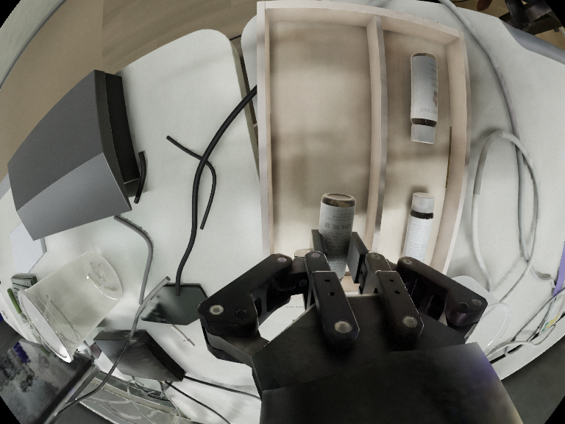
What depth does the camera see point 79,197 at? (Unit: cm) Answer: 18.5 centimetres.
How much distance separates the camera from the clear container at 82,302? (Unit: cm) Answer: 19.3 centimetres.
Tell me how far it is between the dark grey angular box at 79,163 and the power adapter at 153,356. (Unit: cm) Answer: 31.2 centimetres.
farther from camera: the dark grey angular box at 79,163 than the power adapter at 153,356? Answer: No.
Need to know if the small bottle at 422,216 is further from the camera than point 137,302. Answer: No.
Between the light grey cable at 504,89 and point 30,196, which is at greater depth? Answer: Point 30,196.
